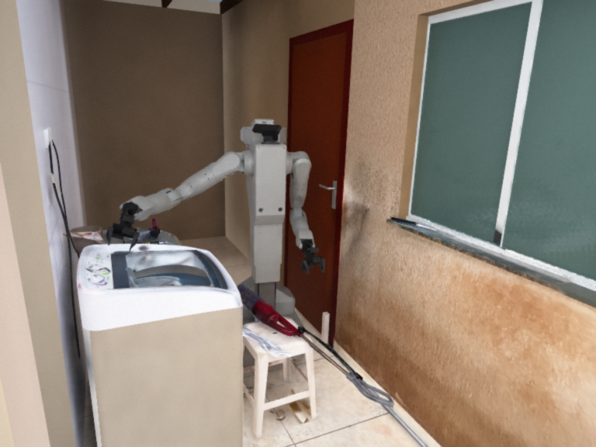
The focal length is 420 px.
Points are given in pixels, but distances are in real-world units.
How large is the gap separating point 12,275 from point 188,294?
4.501ft

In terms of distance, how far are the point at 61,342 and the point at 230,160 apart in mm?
1295

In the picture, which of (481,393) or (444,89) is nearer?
(481,393)

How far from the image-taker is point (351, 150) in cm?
261.5

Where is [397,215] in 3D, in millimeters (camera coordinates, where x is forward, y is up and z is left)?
(2254, 43, -530)

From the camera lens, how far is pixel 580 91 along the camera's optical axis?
1.428 meters

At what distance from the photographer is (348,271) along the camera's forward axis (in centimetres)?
277.5

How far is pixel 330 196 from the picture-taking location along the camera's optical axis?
9.554ft

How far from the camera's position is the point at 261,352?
2142 mm

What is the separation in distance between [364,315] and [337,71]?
5.069 ft

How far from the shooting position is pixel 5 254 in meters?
0.392

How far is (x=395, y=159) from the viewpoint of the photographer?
7.321 ft

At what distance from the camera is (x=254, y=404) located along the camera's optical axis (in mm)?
2198

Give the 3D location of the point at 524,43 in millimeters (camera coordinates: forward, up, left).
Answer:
(1596, 680, -852)

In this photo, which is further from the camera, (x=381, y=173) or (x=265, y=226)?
(x=265, y=226)

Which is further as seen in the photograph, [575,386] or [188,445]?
[188,445]

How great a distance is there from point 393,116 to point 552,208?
93.7 centimetres
